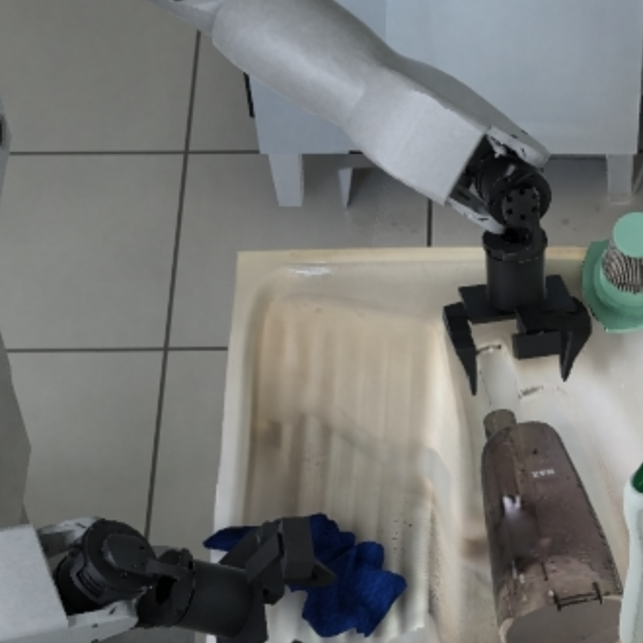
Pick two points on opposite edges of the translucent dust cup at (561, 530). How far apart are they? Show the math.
Physical span ~ 11.3 cm
Endpoints: (487, 539), (601, 526)
Span in the image = sqrt((601 - 487)**2 + (539 - 526)**2) = 115 px
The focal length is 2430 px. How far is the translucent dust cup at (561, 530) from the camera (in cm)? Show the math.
Depth = focal length * physical span / span in the image = 2430 * 11.3 / 115 = 238.8 cm
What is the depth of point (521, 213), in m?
2.26
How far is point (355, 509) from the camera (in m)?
2.31
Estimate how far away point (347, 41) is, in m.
2.26
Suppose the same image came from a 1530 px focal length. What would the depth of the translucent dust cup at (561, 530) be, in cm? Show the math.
Depth = focal length * physical span / span in the image = 1530 * 11.3 / 115 = 150.3 cm
